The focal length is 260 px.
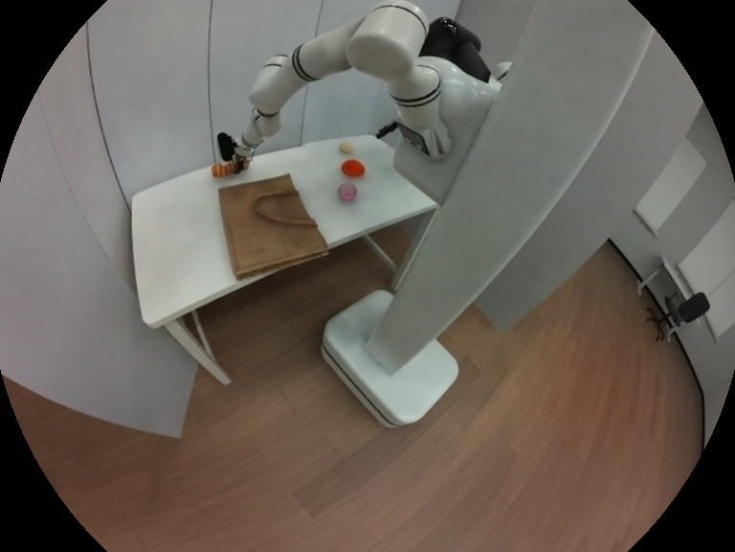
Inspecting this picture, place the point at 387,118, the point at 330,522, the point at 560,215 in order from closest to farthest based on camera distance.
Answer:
the point at 330,522 → the point at 560,215 → the point at 387,118

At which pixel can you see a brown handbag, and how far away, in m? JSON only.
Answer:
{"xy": [285, 235], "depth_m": 0.683}

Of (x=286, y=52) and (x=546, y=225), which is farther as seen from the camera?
(x=546, y=225)

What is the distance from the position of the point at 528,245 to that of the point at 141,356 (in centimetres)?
178.4

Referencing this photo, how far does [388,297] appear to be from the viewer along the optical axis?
119.9 cm

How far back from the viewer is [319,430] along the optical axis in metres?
1.04

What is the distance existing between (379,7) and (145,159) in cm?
92.1

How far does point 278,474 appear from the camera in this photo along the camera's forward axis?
2.841ft

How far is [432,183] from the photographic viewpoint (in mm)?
483

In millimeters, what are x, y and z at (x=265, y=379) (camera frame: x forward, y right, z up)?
(1122, -490, -499)

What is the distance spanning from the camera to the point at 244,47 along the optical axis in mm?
571

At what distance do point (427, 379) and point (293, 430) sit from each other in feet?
2.12

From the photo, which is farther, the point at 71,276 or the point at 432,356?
the point at 432,356

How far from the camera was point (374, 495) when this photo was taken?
2.919 feet

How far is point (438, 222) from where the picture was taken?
49.6 cm

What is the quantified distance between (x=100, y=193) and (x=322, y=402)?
1211 mm

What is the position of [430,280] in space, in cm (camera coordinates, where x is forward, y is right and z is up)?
(58.4, 14.3, -1.0)

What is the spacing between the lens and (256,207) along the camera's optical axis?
71.0 cm
